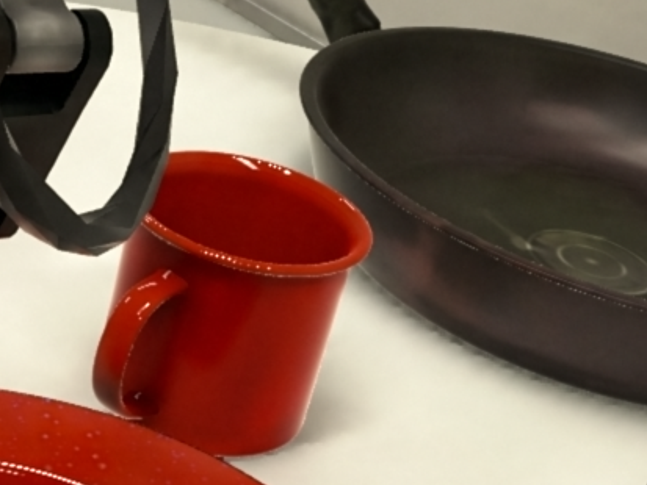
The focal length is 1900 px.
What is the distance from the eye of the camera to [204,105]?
3.190 feet

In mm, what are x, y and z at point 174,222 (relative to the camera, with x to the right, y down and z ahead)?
(-56, -7, 713)

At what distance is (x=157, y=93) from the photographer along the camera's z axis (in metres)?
0.27

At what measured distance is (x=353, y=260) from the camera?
0.66m

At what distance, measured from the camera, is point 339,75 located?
928mm

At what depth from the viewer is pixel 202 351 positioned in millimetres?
656

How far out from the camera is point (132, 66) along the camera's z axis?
99.6 cm

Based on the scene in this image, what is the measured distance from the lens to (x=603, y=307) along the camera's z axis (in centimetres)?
75.2

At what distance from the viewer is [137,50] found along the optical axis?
1019 millimetres

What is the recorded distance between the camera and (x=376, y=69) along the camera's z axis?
962mm
